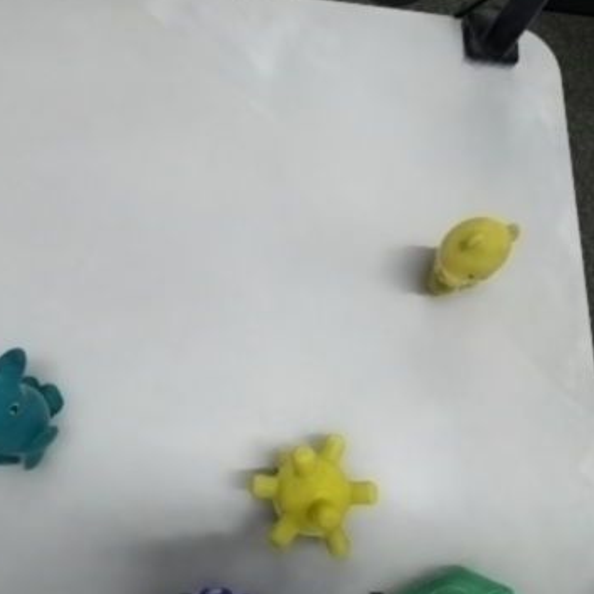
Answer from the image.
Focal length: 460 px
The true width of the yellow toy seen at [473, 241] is 0.039 m.
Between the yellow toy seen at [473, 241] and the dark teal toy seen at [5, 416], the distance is 0.280 m.
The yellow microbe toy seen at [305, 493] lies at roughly 0.258 m from the camera.
